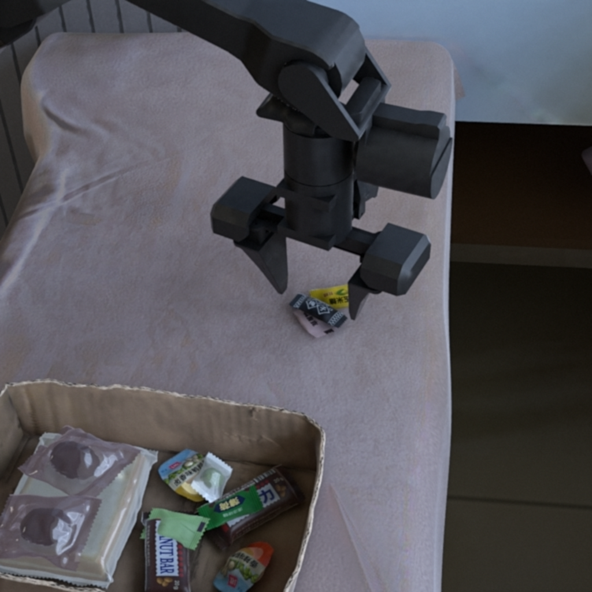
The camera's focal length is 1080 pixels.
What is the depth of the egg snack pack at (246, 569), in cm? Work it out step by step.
True size ≈ 2.7 cm
Edges: (231, 555), (257, 580)
Size in the image = √((257 − 231)² + (580 − 555)²) = 36 px
Distance from the camera = focal length × true size / size in the image = 1080 × 2.7 / 36 = 81.0 cm
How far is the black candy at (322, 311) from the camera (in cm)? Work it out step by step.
True size ≈ 5.3 cm
Edges: (294, 297), (344, 322)
Size in the image = √((344 − 294)² + (322 − 297)²) = 56 px
Distance from the camera = focal length × true size / size in the image = 1080 × 5.3 / 56 = 102.2 cm
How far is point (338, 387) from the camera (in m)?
0.924
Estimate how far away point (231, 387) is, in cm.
93.1
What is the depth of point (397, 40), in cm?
135.5
